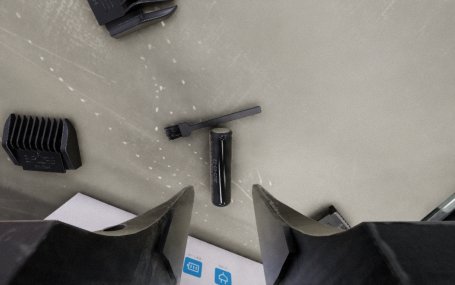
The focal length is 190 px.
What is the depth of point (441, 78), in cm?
14.8
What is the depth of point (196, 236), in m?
0.196
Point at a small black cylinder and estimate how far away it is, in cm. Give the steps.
Pixel: (217, 165)
Edge pixels: (221, 127), (221, 207)
Size in pixels = 207 - 127 = 80 px
Real size ≈ 6.8 cm
Depth = focal length · real size / size in pixels = 190 · 6.8 / 80 = 16.1 cm
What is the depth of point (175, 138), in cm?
15.7
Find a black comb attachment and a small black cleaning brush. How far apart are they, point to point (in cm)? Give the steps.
Black comb attachment: pixel (49, 159), depth ≈ 15.2 cm
Small black cleaning brush: pixel (186, 128), depth ≈ 15.4 cm
Difference across the image ≈ 11.2 cm
Depth difference = 15.4 - 15.2 = 0.2 cm
Straight-line distance = √(difference across the image² + depth difference²) = √(11.2² + 0.2²) = 11.2 cm
